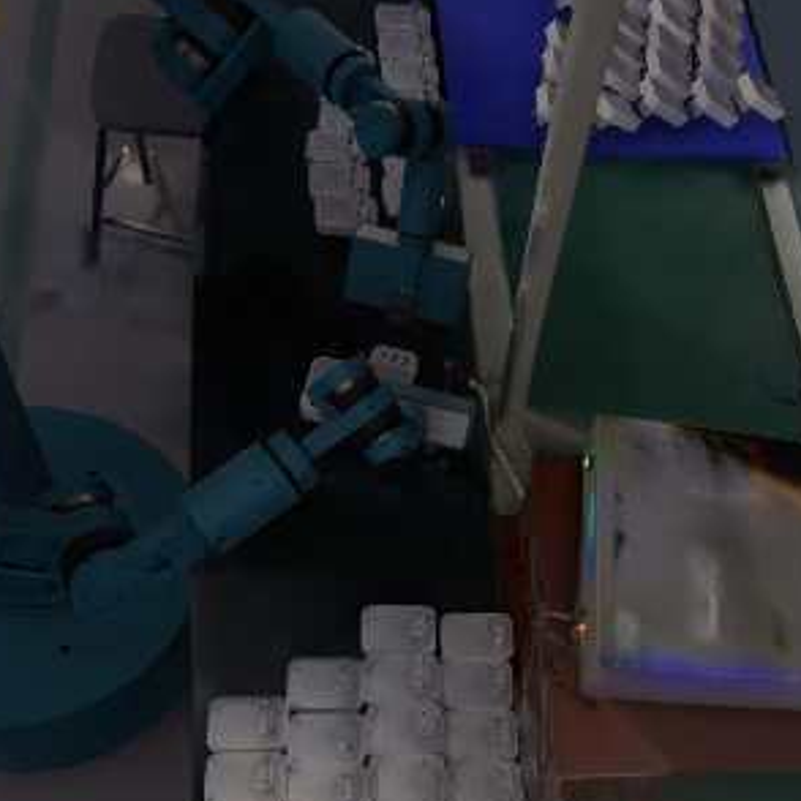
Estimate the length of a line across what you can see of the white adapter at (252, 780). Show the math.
Real size ~ 8.3 cm
Edges: (204, 780), (285, 780)
Size in pixels = 285 - 204 = 81 px
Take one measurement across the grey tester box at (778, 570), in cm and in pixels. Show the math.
Real size ~ 30.9 cm
Edges: (770, 708), (787, 438)
Size in pixels = sqrt((787 - 770)**2 + (708 - 438)**2) = 271 px
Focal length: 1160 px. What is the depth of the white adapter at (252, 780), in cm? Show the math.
Depth = focal length * real size / size in pixels = 1160 * 8.3 / 81 = 118.9 cm
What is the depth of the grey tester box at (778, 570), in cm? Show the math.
Depth = focal length * real size / size in pixels = 1160 * 30.9 / 271 = 132.3 cm
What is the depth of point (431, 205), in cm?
133.2
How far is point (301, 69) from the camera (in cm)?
130.4
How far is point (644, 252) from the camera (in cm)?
173.1
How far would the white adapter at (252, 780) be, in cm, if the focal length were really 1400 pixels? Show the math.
Depth = focal length * real size / size in pixels = 1400 * 8.3 / 81 = 143.5 cm
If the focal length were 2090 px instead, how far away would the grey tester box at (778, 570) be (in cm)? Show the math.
Depth = focal length * real size / size in pixels = 2090 * 30.9 / 271 = 238.3 cm
